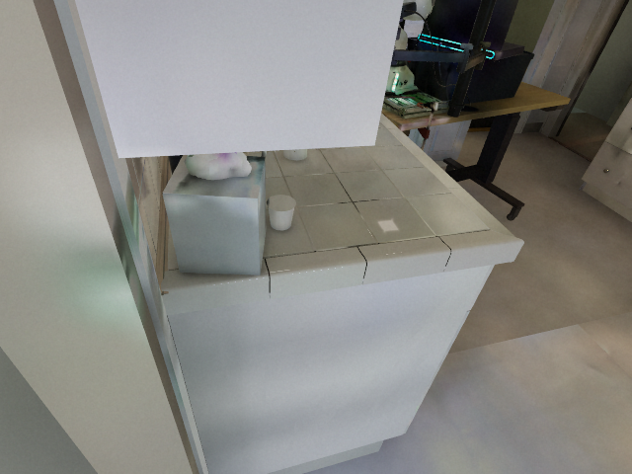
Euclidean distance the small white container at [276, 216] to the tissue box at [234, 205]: 0.151m
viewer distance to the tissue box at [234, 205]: 0.465m
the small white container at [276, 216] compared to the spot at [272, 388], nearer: The small white container at [276, 216]
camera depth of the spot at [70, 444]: 0.507m
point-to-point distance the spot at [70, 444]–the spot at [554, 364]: 1.722m
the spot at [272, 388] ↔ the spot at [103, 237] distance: 0.565m
